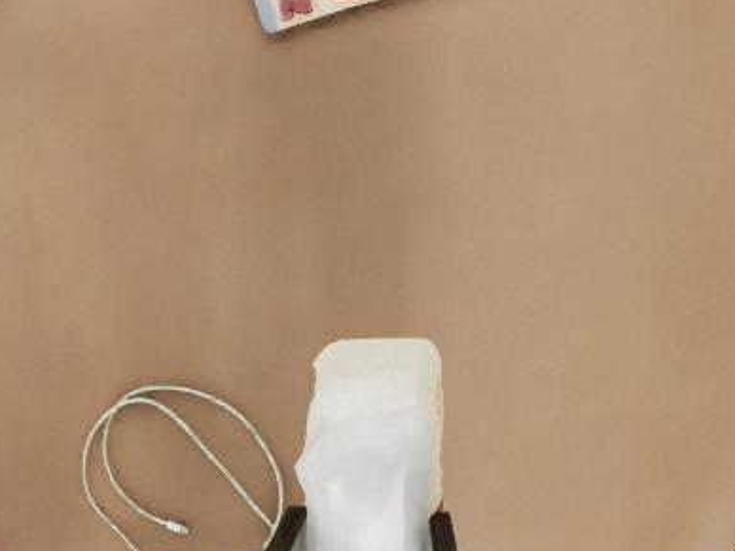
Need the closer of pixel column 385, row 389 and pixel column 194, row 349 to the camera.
Pixel column 385, row 389
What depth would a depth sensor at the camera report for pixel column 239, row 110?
40.8 cm
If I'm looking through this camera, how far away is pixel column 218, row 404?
40.0 cm
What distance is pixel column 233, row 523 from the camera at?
39.5 cm
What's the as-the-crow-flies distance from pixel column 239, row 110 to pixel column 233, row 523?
35.7 cm
